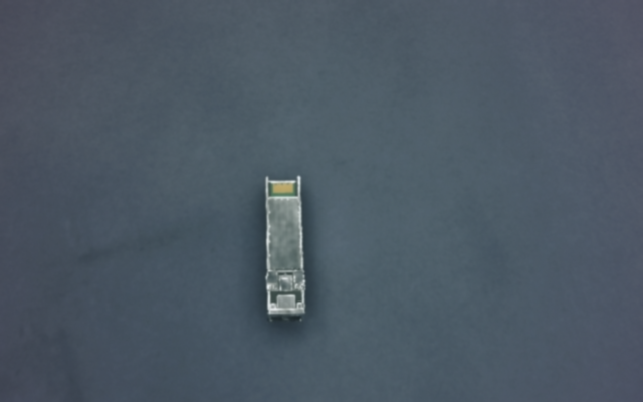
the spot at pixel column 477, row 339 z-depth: 254 millimeters
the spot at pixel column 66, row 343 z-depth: 242 millimeters
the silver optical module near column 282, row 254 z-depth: 253 millimeters
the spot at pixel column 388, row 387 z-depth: 243 millimeters
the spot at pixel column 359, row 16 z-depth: 316 millimeters
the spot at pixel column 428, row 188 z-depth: 280 millimeters
